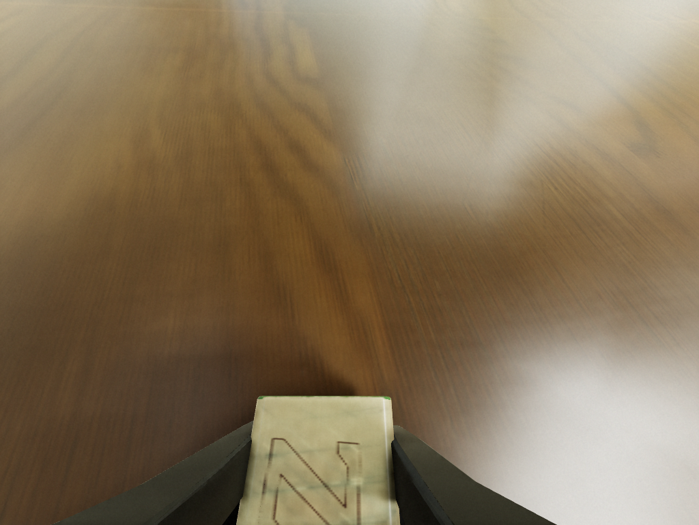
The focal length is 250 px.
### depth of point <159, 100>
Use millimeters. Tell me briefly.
Somewhere near 183 mm.

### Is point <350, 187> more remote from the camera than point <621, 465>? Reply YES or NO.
YES

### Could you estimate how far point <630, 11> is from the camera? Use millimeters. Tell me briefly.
Looks like 275 mm.

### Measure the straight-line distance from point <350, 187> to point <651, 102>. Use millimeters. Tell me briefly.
Estimated: 239 mm.

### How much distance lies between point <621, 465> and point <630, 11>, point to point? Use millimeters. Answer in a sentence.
The distance is about 446 mm.

